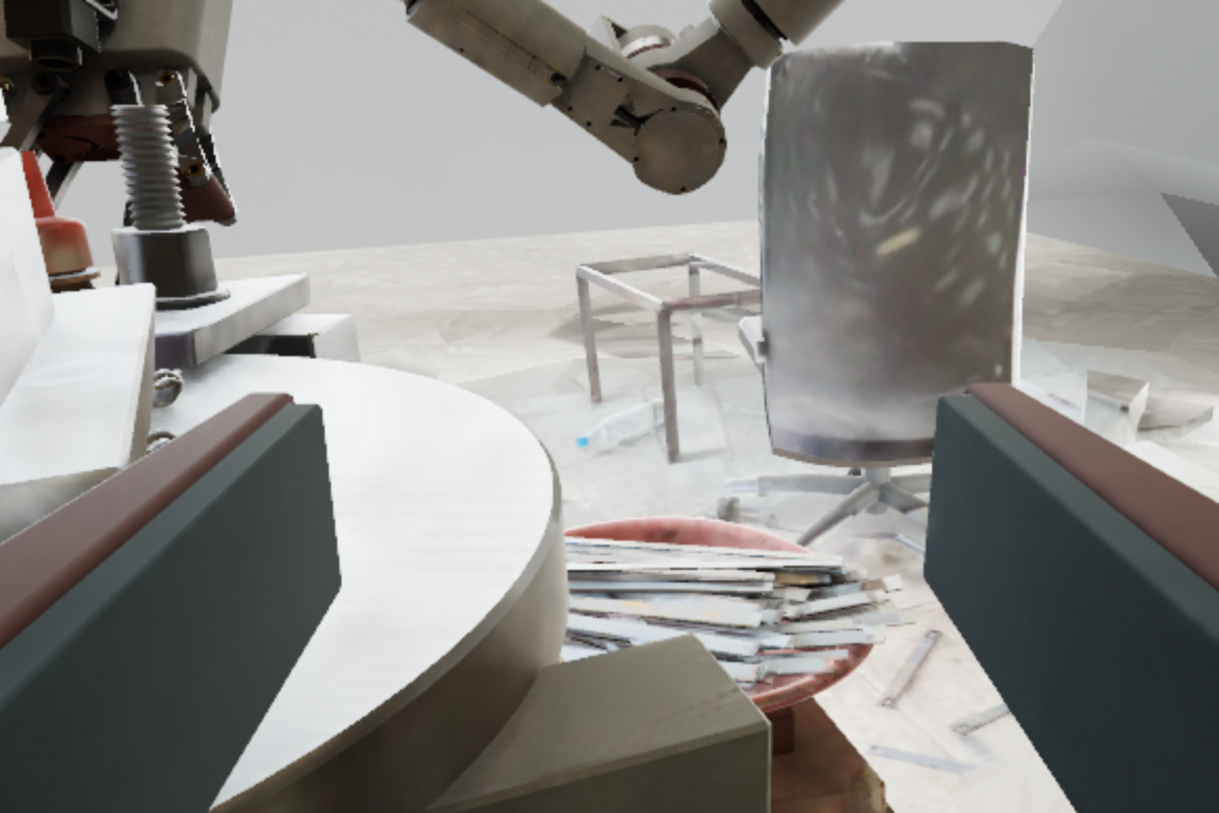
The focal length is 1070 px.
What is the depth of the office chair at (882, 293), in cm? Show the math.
Actual span ≈ 42.6 cm
Endpoints: (760, 284), (1022, 305)
Apparent span = √((1022 - 760)² + (305 - 284)²) = 263 px
Depth = focal length · actual span / apparent span = 1070 · 42.6 / 263 = 173.3 cm
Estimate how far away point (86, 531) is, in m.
0.07
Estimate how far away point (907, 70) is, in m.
1.36
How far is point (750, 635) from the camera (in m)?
0.82
